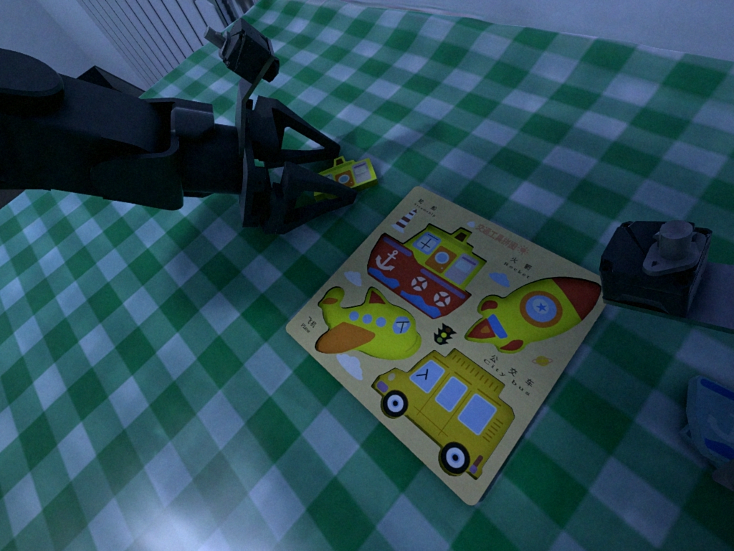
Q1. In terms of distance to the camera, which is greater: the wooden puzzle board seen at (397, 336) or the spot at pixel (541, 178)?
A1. spot at pixel (541, 178)

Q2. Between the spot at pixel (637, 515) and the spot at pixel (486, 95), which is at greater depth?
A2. spot at pixel (486, 95)

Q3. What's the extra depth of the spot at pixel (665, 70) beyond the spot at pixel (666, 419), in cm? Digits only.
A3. 10.8

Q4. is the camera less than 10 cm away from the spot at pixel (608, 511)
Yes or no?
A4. No

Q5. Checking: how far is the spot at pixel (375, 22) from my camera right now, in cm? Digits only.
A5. 45.4

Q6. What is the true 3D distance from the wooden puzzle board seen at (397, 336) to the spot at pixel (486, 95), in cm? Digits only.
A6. 28.0

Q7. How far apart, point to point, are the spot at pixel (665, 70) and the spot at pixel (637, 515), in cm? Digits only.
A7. 36.5

